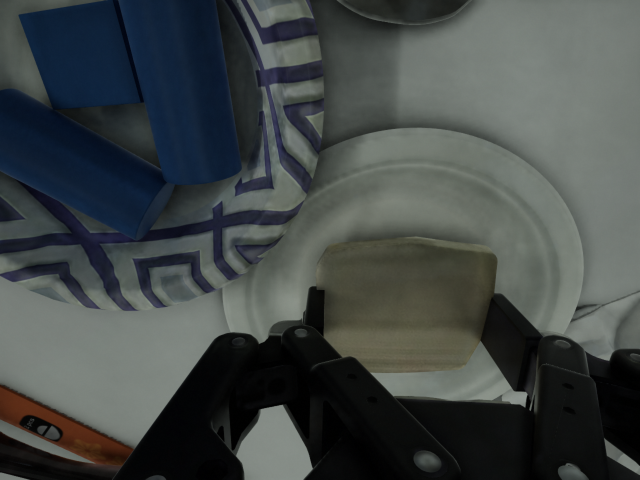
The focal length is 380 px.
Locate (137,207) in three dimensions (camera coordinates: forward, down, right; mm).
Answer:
(133, -11, -63)

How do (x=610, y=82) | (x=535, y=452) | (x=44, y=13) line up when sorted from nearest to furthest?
(x=535, y=452) < (x=44, y=13) < (x=610, y=82)

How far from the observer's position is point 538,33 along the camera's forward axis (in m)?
0.14

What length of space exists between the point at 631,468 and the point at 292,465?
0.575 ft

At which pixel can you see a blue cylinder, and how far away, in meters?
[133,197], 0.132 meters

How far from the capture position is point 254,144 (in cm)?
14.6

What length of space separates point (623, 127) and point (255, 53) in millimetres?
143

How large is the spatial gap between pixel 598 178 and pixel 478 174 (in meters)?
0.06

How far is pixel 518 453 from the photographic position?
0.08 metres

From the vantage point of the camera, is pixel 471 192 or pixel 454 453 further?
pixel 471 192

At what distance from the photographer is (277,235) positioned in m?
0.13

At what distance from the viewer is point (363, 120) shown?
0.493 feet

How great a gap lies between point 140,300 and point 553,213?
0.521ft

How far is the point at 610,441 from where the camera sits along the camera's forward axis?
11.3 centimetres

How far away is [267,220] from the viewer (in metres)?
0.13

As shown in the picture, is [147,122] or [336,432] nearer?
[336,432]

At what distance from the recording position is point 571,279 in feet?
0.52

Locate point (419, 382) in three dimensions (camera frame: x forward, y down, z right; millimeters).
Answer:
(200, 75, 52)

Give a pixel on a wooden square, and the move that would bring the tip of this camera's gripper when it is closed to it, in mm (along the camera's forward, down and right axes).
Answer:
(446,286), offset (-18, -9, 15)
